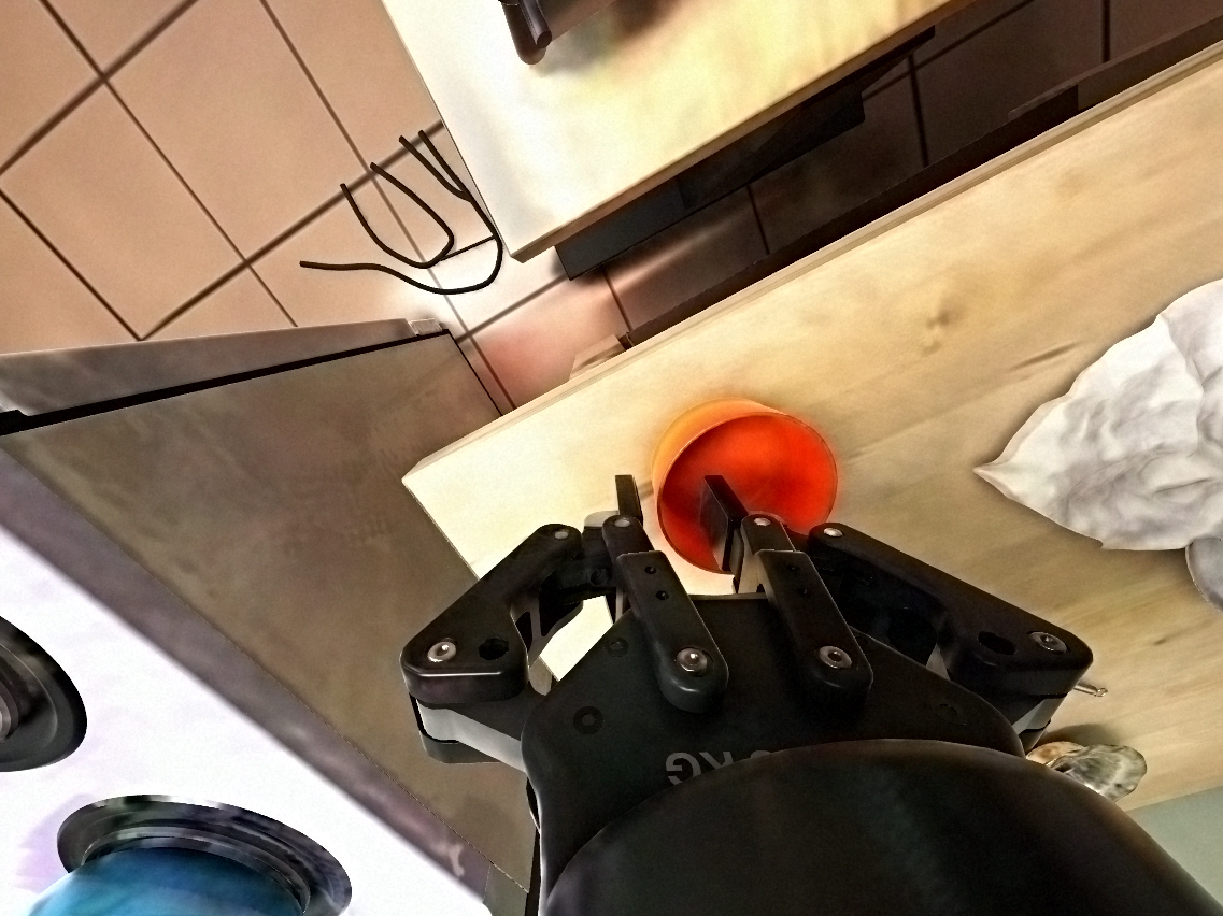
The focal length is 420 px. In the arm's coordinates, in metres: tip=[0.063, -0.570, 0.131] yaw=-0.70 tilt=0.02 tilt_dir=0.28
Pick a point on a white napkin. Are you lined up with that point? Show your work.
White napkin: at (1115, 486)
Where the gripper would land: (655, 468)
Error right in the picture ≈ 0.247 m
Error up in the picture ≈ -0.017 m
Picture right, in the arm's axes = (cos(yaw), sin(yaw)) = (cos(-0.70), sin(-0.70)) = (0.765, -0.644)
Picture up, in the arm's axes = (-sin(yaw), cos(yaw)) = (0.644, 0.765)
Move = error right × picture right + error up × picture up = 0.247 × (0.765, -0.644) + (-0.017) × (0.644, 0.765) = (0.178, -0.172) m
Target = tip + move = (0.063, -0.570) + (0.178, -0.172) = (0.241, -0.742) m
Distance to move = √(0.178² + (-0.172)²) = 0.248 m
Lined up (within 0.02 m)? 0.248 ≥ 0.02, so no
